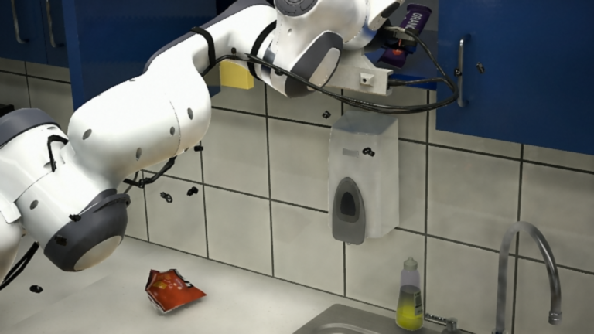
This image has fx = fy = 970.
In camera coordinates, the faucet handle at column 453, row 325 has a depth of 1.95 meters.
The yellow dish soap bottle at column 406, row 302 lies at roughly 2.04 meters from the camera.
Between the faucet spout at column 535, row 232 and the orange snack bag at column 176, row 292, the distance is 0.85 meters.
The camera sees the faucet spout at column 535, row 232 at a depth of 1.71 meters.
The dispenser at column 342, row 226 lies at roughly 2.02 meters from the camera.
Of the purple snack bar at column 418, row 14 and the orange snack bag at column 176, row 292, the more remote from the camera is the orange snack bag.
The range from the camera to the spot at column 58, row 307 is 2.21 meters.
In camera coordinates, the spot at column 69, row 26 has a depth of 1.29 meters.
